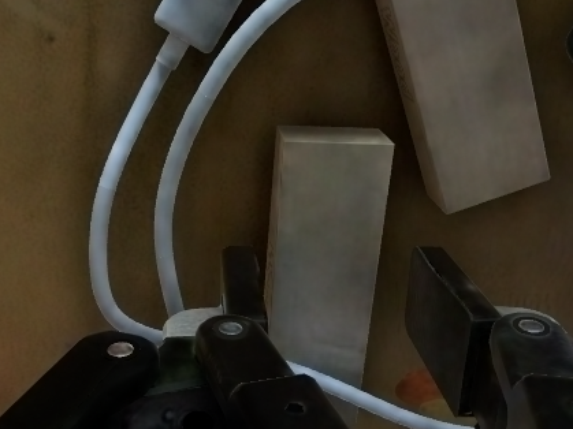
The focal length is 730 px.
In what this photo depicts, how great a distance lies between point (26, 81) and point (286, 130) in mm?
60

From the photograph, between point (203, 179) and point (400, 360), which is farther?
point (400, 360)

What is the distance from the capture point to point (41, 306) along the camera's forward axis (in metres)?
0.181

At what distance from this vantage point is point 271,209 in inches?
6.95

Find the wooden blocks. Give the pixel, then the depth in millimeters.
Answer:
(473,130), 164 millimeters

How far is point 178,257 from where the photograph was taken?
181 mm

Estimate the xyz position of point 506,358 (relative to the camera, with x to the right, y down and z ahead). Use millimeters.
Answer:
(35, 23, 119)

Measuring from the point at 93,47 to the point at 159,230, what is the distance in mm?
47

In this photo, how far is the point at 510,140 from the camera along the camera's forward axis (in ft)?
0.543

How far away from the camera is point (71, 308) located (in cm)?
18.2

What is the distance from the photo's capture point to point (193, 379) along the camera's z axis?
11.6 centimetres

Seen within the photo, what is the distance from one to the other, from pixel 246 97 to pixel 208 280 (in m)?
0.048

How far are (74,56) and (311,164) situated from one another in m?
0.058

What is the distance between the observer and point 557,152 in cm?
18.4

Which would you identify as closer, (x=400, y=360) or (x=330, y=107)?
(x=330, y=107)

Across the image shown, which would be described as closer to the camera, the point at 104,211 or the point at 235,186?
the point at 104,211

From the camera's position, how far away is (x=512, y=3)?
6.11 inches

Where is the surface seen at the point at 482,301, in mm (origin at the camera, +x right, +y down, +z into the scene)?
(37, 17, 142)

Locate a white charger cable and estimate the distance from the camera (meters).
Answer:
(166, 202), 0.145 meters
